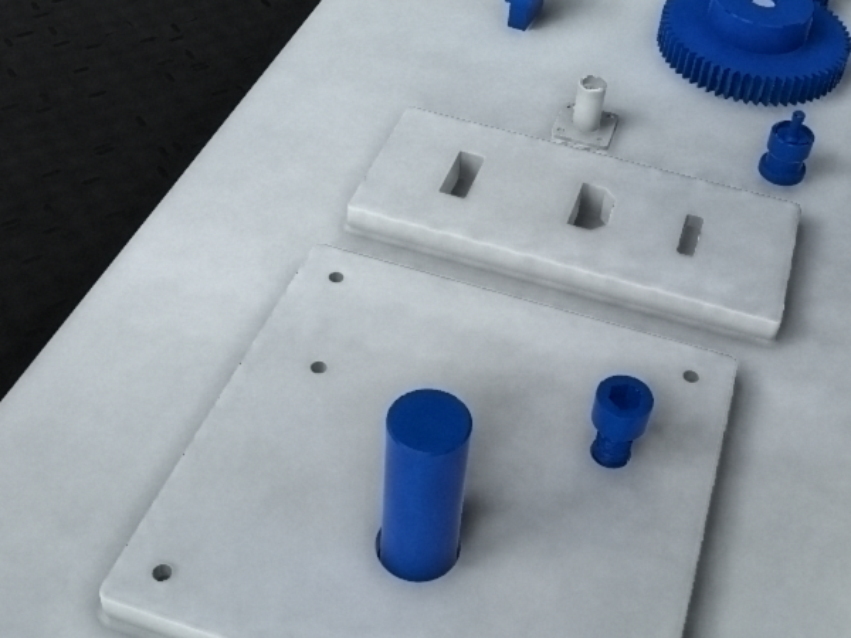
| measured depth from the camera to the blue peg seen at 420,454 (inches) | 8 |
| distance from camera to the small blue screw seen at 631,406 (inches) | 10 |
